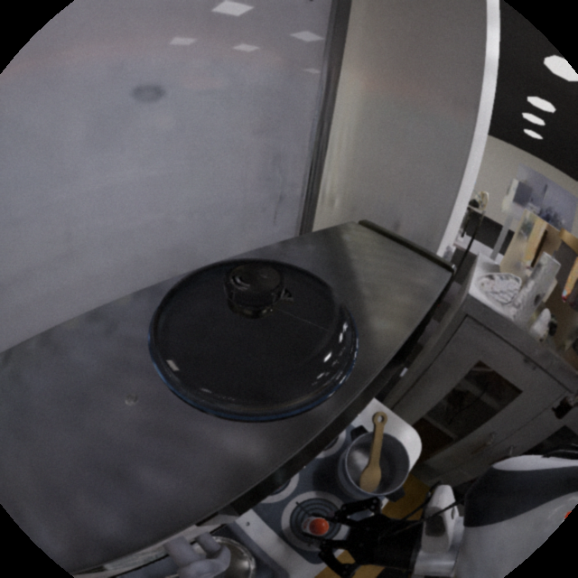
Taking 0.07 metres as the threshold, is the glass pot lid @ [285, 350] beyond it from the camera?
Yes

The wooden spoon @ [374, 478] is how far from the camera? Give it in m. Reply in plain English.
The depth is 0.331 metres.

Tell me which of the grey cabinet @ [481, 365] and the red capped shaker @ [318, 523] is more distant from the lens. Reply in plain English.
That would be the grey cabinet.

Depth estimate for pixel [361, 501], please. Give it in m. Reply in plain English.
Its depth is about 0.257 metres.

How far back from pixel [158, 372] is pixel [326, 557] along the optical axis? Give it in m. Reply in plain English.
0.087 metres, approximately.

camera to pixel [540, 293] distance pls
Give it in m. Reply in plain English.
The camera is 0.392 metres from pixel [540, 293].

Could you tell me how far apart the glass pot lid @ [285, 350] and the red capped shaker @ [318, 523] really are? Give it in m. Reply in plain English.
About 0.339 metres apart.

Judging from the image, how far is the grey cabinet @ [481, 365] from pixel [158, 372]? Give it in m. Reply in plain English.
I'd say 0.782 metres.

